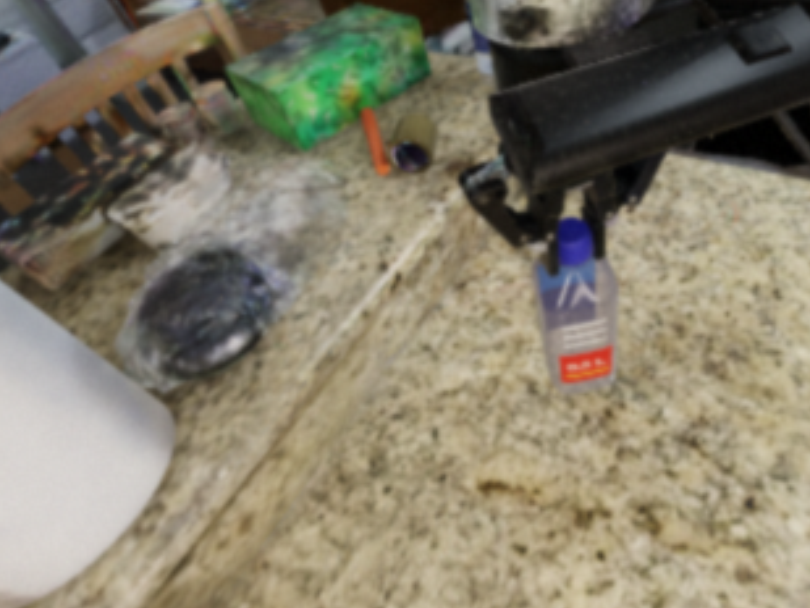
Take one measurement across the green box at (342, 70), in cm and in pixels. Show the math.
True size ≈ 26.7 cm
Endpoints: (252, 115), (421, 31)
Apparent size = √((421 - 252)² + (115 - 31)²) = 189 px
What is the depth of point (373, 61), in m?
0.709
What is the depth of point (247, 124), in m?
0.788
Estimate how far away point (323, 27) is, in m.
0.757
